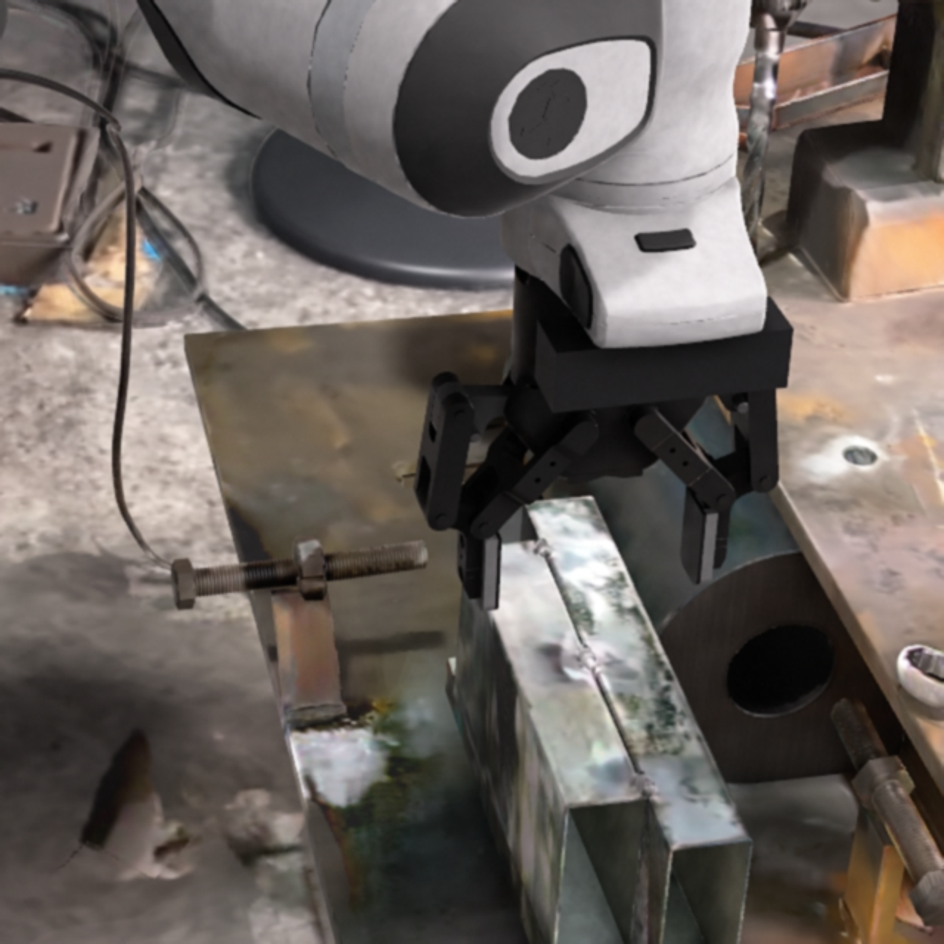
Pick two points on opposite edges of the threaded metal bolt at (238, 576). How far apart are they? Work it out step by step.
Real size: about 6.6 cm
Edge pixels: (172, 585), (297, 569)
Size in the image = sqrt((297 - 172)^2 + (585 - 569)^2) = 126 px
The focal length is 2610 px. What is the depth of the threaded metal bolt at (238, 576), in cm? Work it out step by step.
Depth = focal length * real size / size in the image = 2610 * 6.6 / 126 = 136.7 cm
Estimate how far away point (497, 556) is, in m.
1.057
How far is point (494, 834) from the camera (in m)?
1.287
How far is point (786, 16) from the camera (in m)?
1.362
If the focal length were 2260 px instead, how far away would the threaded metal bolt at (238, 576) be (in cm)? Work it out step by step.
Depth = focal length * real size / size in the image = 2260 * 6.6 / 126 = 118.4 cm
